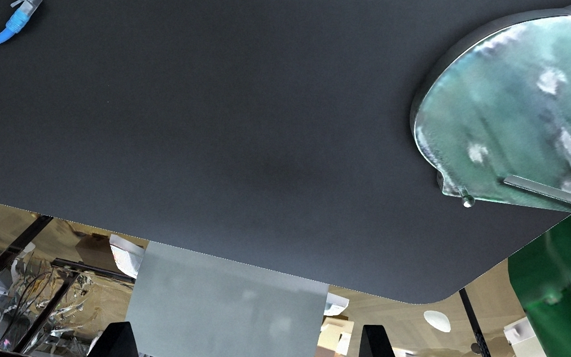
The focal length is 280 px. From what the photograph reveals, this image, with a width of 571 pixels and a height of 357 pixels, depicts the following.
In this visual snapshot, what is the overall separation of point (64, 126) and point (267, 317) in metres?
0.596

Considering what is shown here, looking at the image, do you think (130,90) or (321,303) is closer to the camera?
(130,90)

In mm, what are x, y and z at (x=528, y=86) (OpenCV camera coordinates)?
(182, -69, 209)

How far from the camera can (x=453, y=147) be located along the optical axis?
250 millimetres

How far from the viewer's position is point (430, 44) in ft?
0.712

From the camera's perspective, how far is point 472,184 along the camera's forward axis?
0.900 feet

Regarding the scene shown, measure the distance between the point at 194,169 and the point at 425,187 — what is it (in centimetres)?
26.7

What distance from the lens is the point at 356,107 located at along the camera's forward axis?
25.8 centimetres

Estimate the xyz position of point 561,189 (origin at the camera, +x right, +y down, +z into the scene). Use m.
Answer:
(0.263, 0.011, 0.266)

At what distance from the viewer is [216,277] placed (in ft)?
2.401

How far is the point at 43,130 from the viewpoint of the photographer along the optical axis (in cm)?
32.4

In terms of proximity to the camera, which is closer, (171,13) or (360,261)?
(171,13)

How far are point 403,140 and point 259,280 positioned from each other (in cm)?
58.7

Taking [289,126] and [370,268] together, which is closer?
[289,126]

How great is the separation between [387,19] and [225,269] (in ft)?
2.257

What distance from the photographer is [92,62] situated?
0.261 meters

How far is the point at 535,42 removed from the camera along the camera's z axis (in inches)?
7.49
